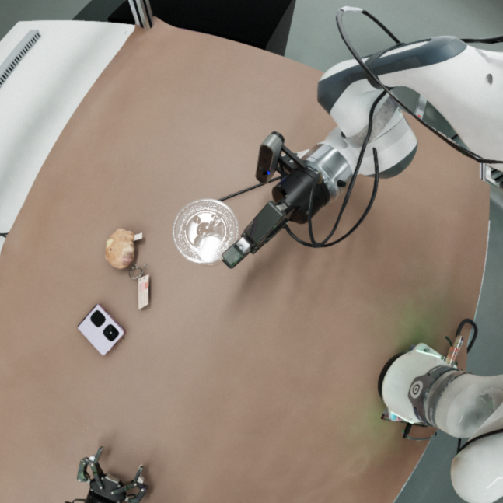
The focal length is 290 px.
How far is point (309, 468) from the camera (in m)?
0.494
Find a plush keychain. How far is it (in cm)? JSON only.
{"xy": [124, 246], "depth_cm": 56.1}
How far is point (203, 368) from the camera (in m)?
0.551
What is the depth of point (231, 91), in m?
0.683
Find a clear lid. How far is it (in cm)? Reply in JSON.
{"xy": [228, 225], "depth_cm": 43.5}
